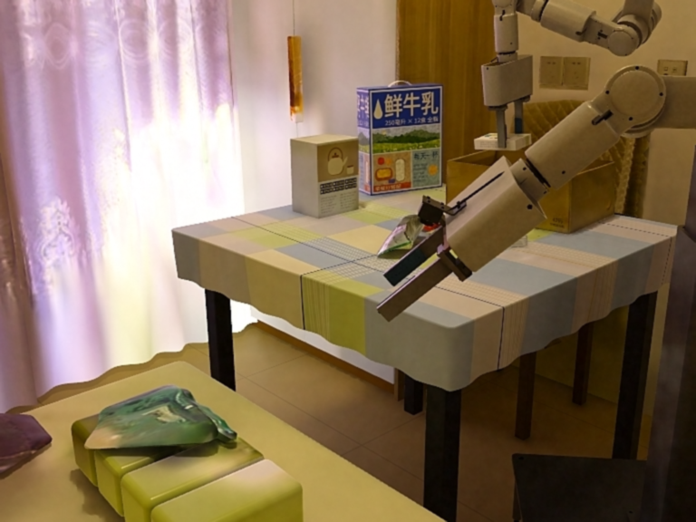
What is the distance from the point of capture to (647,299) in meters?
1.715

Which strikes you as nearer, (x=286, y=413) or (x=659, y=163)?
(x=659, y=163)

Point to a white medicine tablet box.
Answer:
(514, 144)

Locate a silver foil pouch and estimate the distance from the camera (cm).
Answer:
[403,240], 153.0 cm

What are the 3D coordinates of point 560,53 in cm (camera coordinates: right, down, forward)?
(65.4, -64.0, 233.4)

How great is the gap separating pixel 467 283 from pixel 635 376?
0.655 m

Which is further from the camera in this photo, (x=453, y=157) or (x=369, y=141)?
(x=453, y=157)

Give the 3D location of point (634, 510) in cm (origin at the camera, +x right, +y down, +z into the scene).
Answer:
(54.9, 47.8, 145.2)

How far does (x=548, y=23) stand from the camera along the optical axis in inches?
64.38

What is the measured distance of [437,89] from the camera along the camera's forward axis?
205.8 cm

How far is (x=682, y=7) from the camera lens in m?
2.047

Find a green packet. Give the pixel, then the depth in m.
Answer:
(136,426), 1.197 m

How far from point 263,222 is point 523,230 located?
1.146 meters

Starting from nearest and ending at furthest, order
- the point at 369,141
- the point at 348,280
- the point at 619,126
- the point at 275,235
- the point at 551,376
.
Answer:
the point at 619,126 < the point at 348,280 < the point at 275,235 < the point at 369,141 < the point at 551,376

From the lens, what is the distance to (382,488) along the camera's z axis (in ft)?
4.050

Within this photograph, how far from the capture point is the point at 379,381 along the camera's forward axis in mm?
2577

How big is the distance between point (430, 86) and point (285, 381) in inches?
45.42

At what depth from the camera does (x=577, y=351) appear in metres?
2.412

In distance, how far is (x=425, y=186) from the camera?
212.2 centimetres

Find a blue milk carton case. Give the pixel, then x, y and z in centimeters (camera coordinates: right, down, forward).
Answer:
(395, 135), at (12.8, -33.8, 204.0)

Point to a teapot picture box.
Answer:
(313, 182)

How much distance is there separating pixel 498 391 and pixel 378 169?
3.131ft
